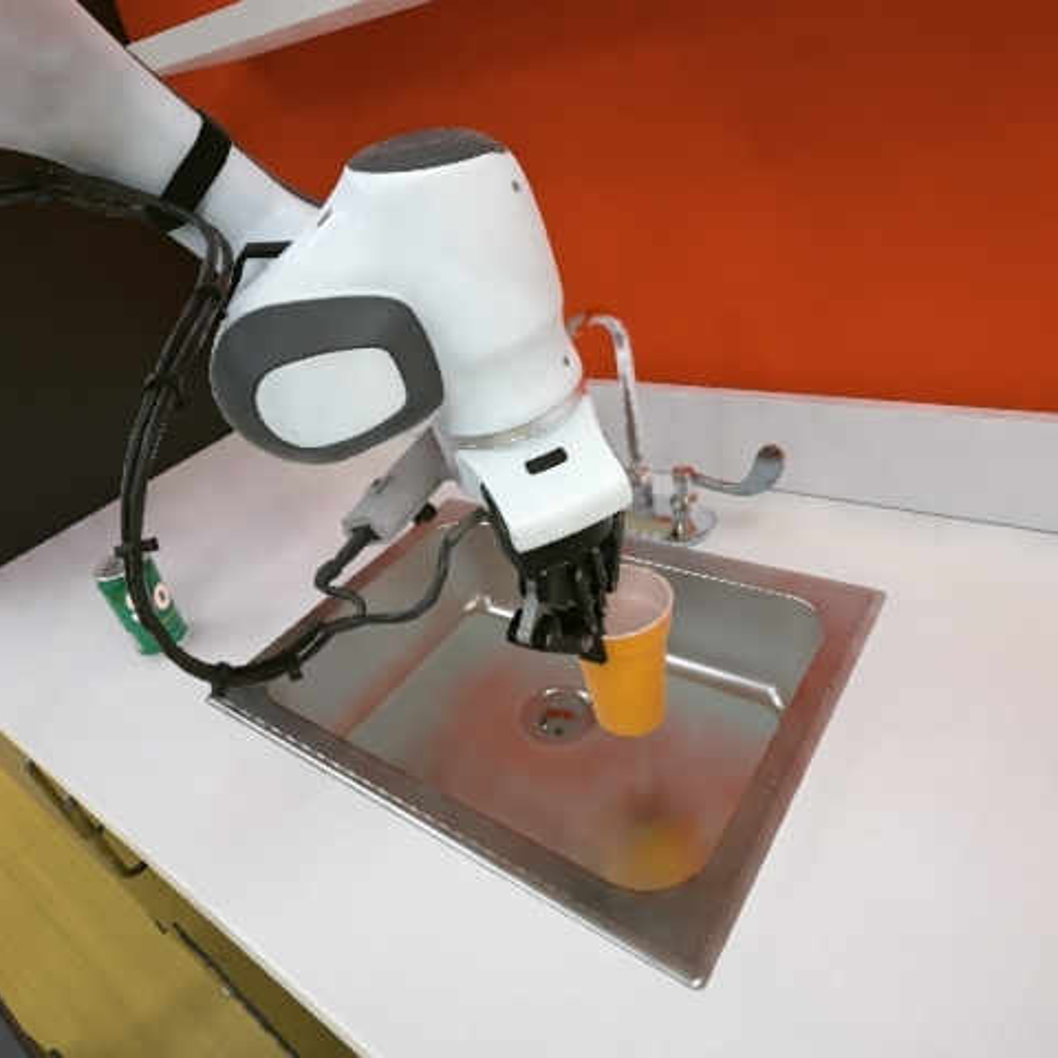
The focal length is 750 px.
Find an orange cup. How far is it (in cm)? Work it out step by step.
Position in the image: (631, 708)
Edges: (618, 733), (630, 566)
Apparent size = √((630 - 618)² + (733 - 566)²) = 167 px
Actual size ≈ 13.2 cm
Distance from the camera = focal length · actual size / apparent size = 750 · 13.2 / 167 = 59.3 cm
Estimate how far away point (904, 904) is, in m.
0.415
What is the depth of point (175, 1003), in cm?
123.2
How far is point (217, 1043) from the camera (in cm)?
116.5
